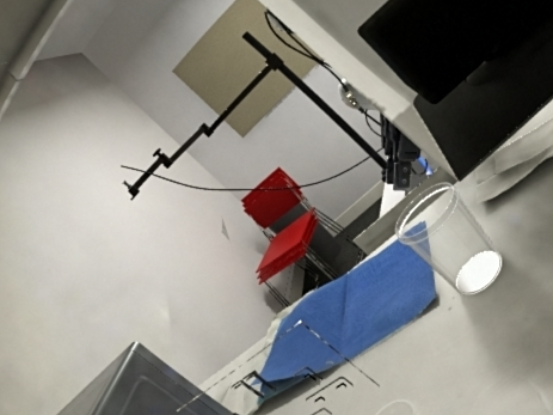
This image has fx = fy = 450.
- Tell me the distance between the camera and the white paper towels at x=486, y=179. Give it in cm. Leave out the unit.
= 74.0
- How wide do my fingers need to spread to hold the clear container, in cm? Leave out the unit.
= 8.4
